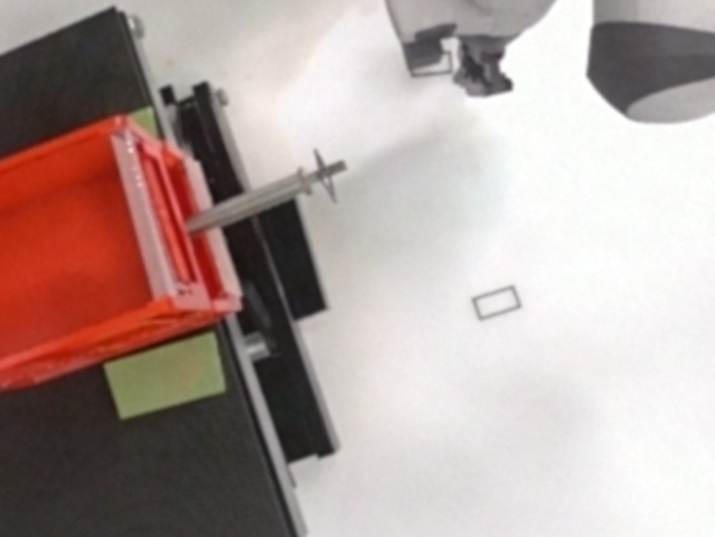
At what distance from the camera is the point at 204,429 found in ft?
1.98

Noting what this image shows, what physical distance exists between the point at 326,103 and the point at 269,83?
2.43 inches

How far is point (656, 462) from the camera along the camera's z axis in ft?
2.75

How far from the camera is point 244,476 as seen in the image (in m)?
0.60

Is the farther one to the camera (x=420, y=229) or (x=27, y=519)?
(x=420, y=229)

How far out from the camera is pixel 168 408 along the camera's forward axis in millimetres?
606

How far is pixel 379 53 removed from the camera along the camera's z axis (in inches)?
34.84

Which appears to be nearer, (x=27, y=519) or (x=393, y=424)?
(x=27, y=519)

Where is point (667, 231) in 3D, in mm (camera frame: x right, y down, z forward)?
(272, -34, 849)

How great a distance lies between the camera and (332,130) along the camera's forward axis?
0.89 m

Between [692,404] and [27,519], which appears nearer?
[27,519]

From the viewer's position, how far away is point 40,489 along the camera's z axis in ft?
2.01

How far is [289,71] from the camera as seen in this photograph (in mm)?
893

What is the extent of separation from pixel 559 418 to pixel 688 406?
0.11 metres

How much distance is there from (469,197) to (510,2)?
26.5 cm

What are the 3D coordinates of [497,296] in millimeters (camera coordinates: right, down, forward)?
(127, 25, 860)

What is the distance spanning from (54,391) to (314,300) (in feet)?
0.96
